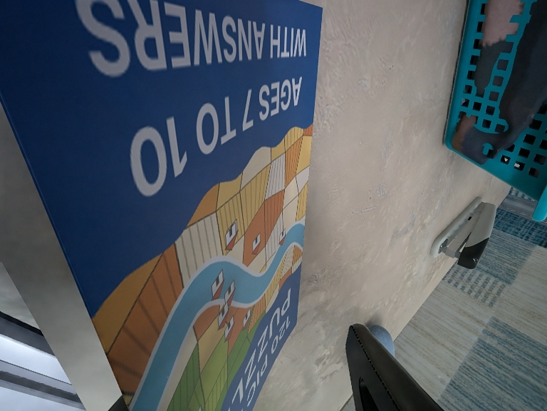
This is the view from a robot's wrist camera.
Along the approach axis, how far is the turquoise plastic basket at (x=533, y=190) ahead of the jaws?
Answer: 157 mm.
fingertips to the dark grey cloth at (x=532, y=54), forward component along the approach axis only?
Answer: 165 mm.
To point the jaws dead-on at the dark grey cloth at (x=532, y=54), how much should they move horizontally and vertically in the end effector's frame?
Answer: Right: 190 mm, then up: 81 mm.
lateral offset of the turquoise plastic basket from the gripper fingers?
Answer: Right: 230 mm.
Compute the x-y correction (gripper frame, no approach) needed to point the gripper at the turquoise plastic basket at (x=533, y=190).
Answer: Right: 230 mm, then down: 23 mm.
